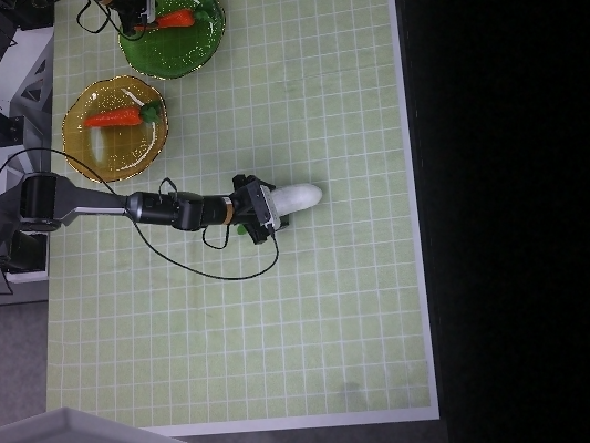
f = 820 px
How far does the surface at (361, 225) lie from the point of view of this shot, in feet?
~5.4 feet
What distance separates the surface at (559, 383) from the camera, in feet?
~7.2 feet
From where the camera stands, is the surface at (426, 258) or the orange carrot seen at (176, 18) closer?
the orange carrot seen at (176, 18)
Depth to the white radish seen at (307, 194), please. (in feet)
~5.4 feet
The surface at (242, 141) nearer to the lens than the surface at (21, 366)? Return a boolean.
true
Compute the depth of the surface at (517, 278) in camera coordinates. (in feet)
~7.5 feet
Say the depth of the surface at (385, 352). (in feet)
~5.1 feet
